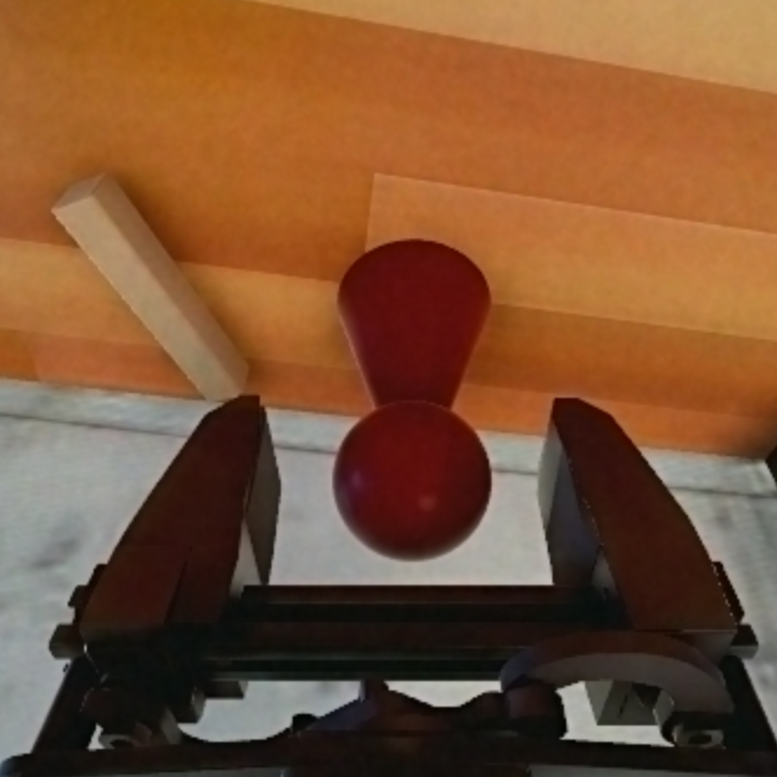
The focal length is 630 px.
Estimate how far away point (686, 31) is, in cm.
11.9
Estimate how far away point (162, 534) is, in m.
0.095
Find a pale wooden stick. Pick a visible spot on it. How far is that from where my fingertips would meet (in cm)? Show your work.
Where the fingertips would meet: at (410, 439), depth ≈ 12.9 cm
Pale wooden stick: at (200, 354), depth ≈ 16.1 cm
Ahead = object depth - fingertip depth = 16.1 - 12.9 = 3.2 cm
Right of the fingertips ≈ -5.4 cm
Down from the fingertips ≈ -1.9 cm
Total distance = √(ahead² + right² + down²) = √(3.2² + (-5.4)² + (-1.9)²) = 6.6 cm
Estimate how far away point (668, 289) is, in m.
0.160
